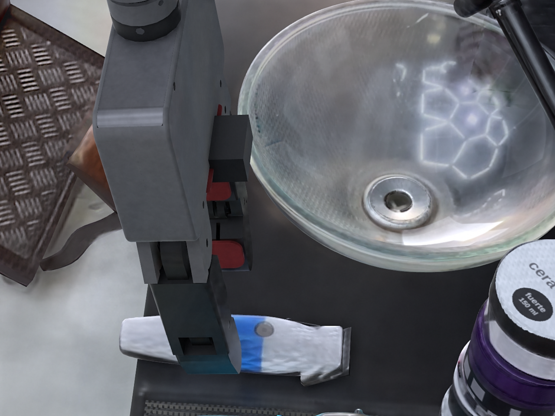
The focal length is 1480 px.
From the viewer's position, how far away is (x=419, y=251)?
43.37 inches

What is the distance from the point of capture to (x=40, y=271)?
2.49 m

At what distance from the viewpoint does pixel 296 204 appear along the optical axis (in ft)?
3.70

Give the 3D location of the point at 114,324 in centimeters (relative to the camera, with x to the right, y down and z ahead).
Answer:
(-26.6, 19.0, 242.8)

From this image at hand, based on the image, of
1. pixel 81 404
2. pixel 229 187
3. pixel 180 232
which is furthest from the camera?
pixel 81 404

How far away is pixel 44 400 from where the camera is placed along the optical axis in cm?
232.6

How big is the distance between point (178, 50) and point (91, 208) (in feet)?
5.67

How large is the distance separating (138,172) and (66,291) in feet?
5.32

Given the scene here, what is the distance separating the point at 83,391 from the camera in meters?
2.34

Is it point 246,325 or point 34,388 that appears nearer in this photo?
point 246,325

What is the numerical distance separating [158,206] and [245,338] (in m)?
0.27

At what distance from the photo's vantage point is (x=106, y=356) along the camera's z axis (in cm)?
238.6

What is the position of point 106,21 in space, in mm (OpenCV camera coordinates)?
(-332, -364, 2891)

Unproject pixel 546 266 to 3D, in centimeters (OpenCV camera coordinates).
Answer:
(17.9, 3.9, 98.7)

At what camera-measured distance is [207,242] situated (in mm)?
966

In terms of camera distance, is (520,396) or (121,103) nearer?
(121,103)

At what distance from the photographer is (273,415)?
1.14 meters

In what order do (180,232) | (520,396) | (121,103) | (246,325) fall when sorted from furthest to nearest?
(246,325)
(520,396)
(180,232)
(121,103)

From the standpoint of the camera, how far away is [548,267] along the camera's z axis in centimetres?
98.7

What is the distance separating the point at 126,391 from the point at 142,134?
1542mm

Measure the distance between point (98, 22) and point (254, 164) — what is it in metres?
1.80

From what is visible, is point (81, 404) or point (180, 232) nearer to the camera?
point (180, 232)

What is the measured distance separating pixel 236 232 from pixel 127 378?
1.29m
